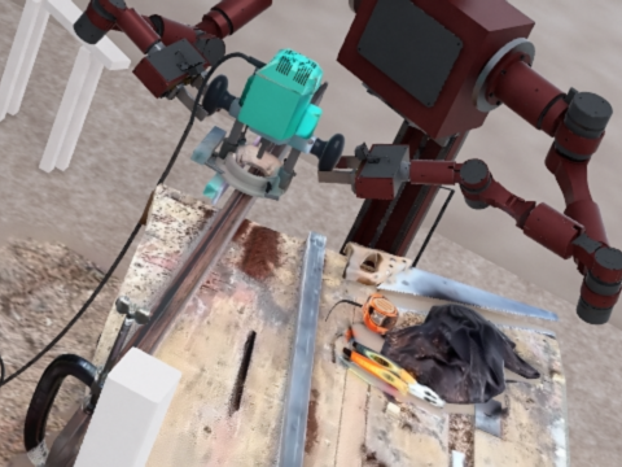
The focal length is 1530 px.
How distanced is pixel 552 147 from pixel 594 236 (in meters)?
0.28

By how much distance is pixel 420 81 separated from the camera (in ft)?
10.52

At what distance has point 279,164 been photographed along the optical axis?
305.2 cm

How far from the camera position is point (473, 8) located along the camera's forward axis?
10.321 feet

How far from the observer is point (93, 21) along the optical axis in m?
3.01

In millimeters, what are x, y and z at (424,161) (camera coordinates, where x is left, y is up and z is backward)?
(-217, 138, -2928)

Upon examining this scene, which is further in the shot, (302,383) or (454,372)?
(454,372)

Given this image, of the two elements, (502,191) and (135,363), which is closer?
(135,363)

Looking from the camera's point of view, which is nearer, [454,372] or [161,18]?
[454,372]

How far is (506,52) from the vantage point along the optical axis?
310.4cm

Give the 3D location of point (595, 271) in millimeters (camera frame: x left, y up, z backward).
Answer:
(-521, -70, -2799)

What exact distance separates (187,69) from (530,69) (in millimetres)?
712

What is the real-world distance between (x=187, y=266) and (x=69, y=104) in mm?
1759

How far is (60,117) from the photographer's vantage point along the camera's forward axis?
4.39m

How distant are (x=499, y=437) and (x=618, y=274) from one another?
0.37 meters

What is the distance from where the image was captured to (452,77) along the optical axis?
315.8cm

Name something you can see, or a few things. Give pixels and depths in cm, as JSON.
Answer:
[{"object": "pliers", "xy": [375, 367], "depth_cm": 277.0}, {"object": "black cloth", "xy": [459, 349], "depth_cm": 287.0}, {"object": "hand saw", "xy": [389, 274], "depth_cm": 302.7}, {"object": "green plunge router", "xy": [266, 113], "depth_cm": 290.9}, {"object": "long brown beam", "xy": [188, 289], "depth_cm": 266.3}, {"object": "grey metal bar", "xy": [293, 445], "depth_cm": 250.0}]

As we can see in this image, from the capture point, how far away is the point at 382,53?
10.677ft
